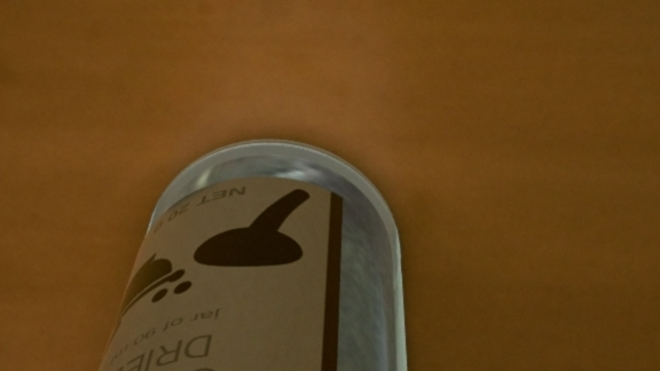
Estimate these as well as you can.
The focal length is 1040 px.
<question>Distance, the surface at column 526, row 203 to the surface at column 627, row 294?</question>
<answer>around 2.6 cm</answer>
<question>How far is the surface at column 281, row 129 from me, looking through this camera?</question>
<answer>around 16.6 cm</answer>
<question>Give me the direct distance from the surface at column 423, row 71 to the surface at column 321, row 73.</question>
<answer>around 1.6 cm</answer>
